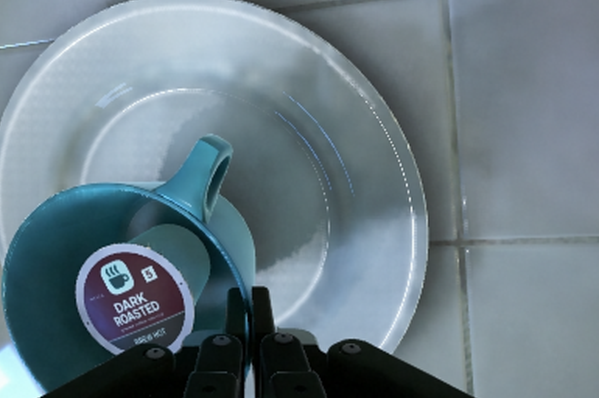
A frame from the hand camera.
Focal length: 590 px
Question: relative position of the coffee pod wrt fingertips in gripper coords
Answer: Estimate: 40 mm to the left, 9 mm up and 11 mm forward.

